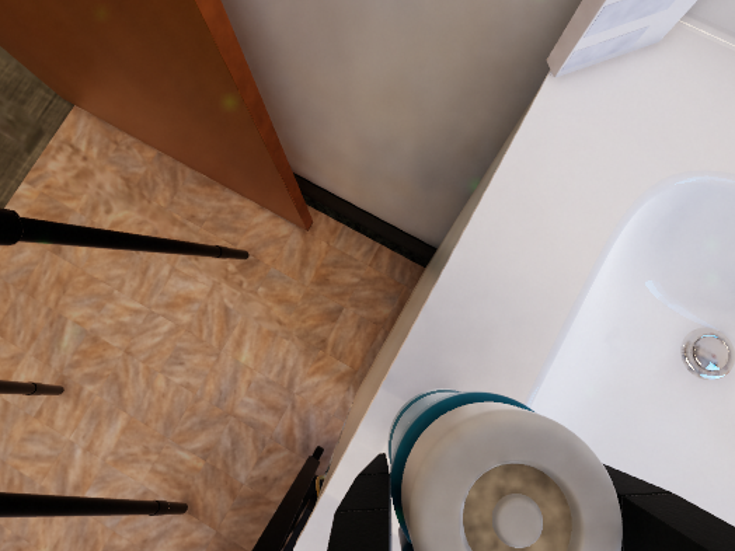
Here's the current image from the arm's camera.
Please give the horizontal and the vertical move that line up the jaws with the sink drain stopper.
Answer:
Right 311 mm and up 17 mm
Along the direction of approach, how far does the sink drain stopper lie ahead of the tips?
Answer:
~212 mm
Along the approach axis only, how far from the fingertips to the white packet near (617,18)?
Answer:
~74 mm
Is the gripper to the left of the white packet in the image?
Answer:
Yes
Wrist camera view: which way, up or down, to aim the gripper at the white packet?
Answer:
Up
